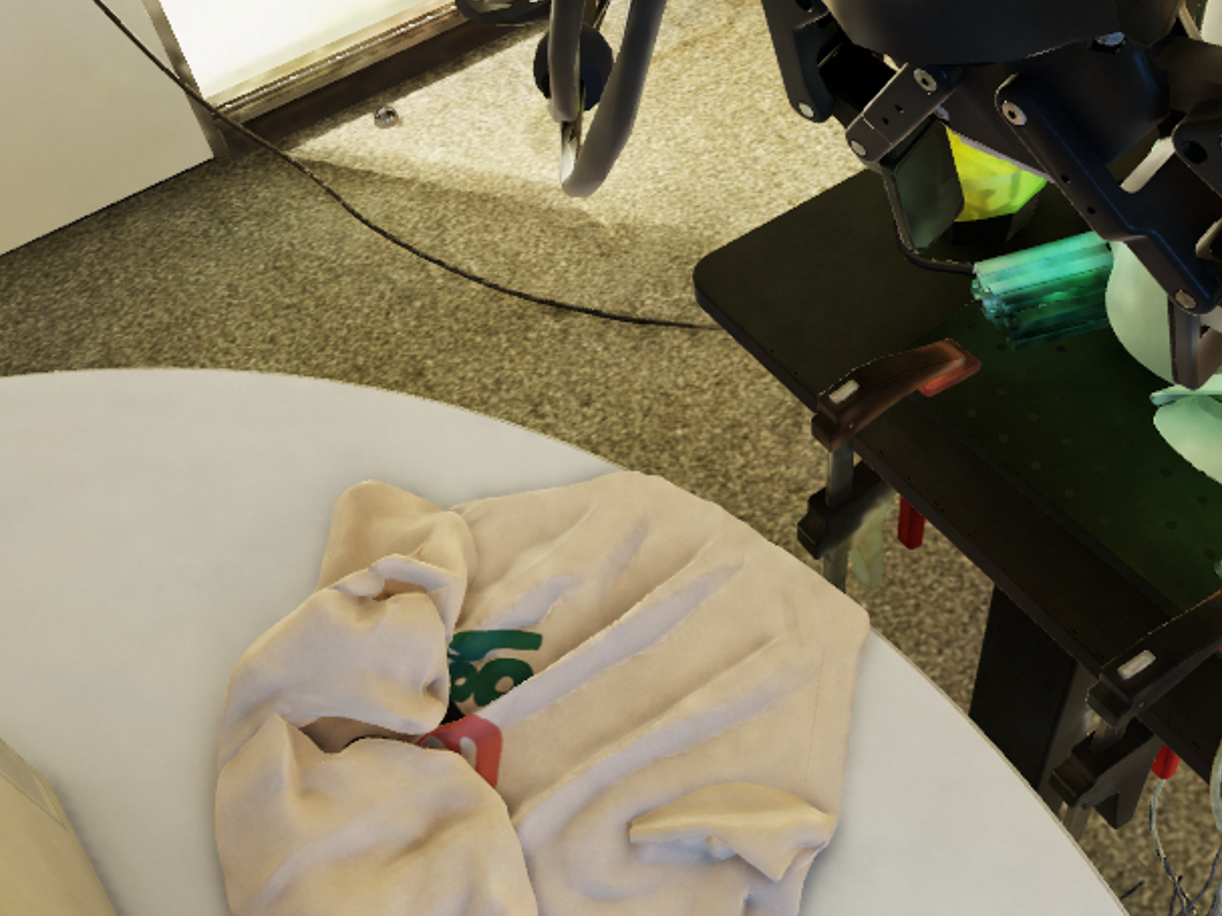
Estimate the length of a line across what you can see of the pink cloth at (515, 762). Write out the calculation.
Physical size: about 32.4 cm
Opposite edges: (217, 762), (845, 762)
Size in the image = 845 - 217 = 628 px
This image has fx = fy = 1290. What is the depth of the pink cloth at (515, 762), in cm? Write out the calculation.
Depth = focal length * physical size / size in the image = 1290 * 32.4 / 628 = 66.6 cm
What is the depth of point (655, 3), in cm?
14.9
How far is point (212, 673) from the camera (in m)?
0.728
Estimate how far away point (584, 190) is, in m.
0.211
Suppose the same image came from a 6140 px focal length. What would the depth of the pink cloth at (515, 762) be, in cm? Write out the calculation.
Depth = focal length * physical size / size in the image = 6140 * 32.4 / 628 = 316.8 cm
